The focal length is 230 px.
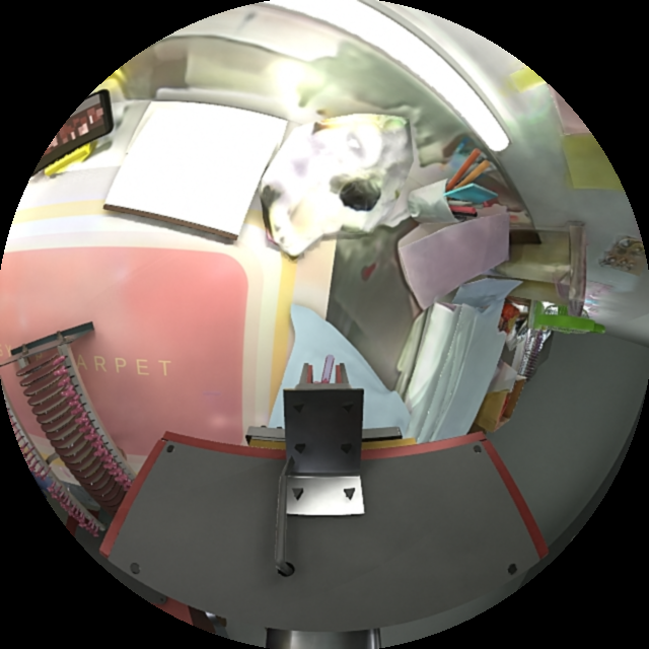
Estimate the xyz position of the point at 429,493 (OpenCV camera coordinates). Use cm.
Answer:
(3.9, 6.3, 6.1)

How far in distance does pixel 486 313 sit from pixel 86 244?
2.305ft

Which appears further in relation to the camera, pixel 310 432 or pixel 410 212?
pixel 410 212

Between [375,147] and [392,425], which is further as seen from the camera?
[392,425]

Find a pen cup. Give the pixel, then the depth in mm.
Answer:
(433,195), 286 mm

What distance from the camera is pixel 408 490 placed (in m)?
0.064

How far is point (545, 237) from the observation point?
0.287m

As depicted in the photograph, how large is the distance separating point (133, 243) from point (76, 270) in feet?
0.286

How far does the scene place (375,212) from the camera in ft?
0.969

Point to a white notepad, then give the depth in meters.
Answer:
(198, 183), 0.190 meters

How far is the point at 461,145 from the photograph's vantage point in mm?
201

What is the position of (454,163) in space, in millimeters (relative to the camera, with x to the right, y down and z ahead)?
(204, -252, 250)

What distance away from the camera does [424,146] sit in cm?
23.4

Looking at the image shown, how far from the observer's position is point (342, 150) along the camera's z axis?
210 millimetres

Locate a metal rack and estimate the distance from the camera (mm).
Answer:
[99, 428], 137 mm

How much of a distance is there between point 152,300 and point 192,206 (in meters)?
0.113

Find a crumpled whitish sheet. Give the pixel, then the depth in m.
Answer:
(331,177), 0.231 m

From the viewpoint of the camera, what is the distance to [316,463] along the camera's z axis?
72mm

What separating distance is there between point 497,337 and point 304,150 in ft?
2.016

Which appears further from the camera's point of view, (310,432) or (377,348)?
(377,348)

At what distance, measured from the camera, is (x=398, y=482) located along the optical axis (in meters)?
0.068
